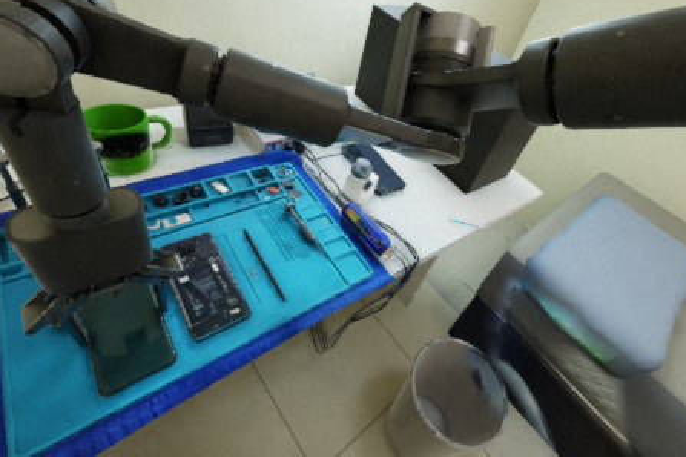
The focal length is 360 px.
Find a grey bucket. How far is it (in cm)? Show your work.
Pixel: (470, 407)
Edge pixels: (397, 397), (506, 397)
Size in the image = 506 - 397 = 109 px
True size ≈ 29.1 cm
Depth = focal length × true size / size in the image = 360 × 29.1 / 109 = 96.1 cm
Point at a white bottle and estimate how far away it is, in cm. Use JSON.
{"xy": [352, 184], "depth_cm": 68.2}
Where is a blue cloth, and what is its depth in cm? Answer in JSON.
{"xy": [118, 430], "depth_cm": 36.6}
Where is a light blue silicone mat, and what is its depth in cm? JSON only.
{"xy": [65, 381], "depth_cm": 38.3}
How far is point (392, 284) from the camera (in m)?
1.488
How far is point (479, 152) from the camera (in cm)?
75.0
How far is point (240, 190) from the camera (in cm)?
63.0
